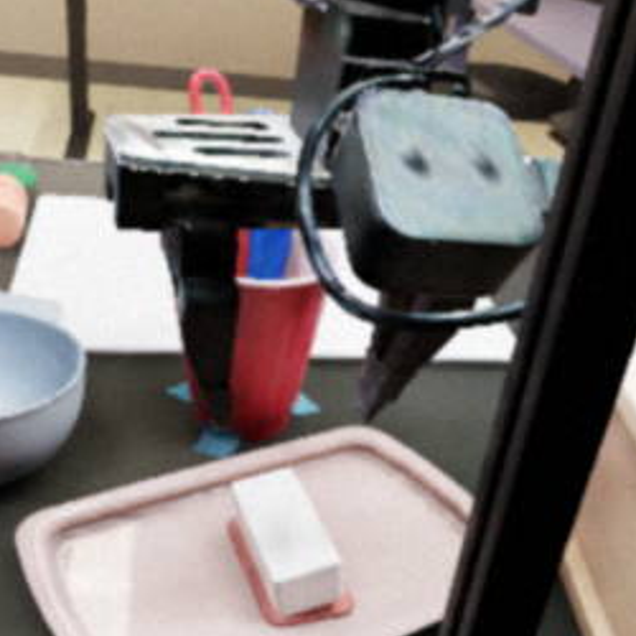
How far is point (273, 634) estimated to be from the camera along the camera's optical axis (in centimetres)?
38.9

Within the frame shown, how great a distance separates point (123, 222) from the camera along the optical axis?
299 mm

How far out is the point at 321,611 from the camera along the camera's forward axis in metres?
0.398

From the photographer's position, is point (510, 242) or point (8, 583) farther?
point (8, 583)

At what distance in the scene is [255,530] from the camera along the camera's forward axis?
1.335 feet

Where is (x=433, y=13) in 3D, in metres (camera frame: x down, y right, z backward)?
(-0.085, 0.033, -0.274)

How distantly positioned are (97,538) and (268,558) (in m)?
0.095

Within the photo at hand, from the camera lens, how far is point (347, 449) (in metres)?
0.519

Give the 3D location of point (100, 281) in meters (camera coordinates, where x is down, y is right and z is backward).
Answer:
(-0.025, -0.157, -0.680)

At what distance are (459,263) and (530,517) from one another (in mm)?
67

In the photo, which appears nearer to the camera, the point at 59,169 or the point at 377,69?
the point at 377,69

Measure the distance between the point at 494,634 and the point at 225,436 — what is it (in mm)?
295

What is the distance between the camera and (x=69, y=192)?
0.860 meters

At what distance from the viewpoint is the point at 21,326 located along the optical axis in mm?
523

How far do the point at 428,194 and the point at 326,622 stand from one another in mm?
238

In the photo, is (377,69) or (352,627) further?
(352,627)

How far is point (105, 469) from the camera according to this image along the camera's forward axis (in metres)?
0.491

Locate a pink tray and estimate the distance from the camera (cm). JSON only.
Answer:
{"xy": [174, 629], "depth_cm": 38.6}
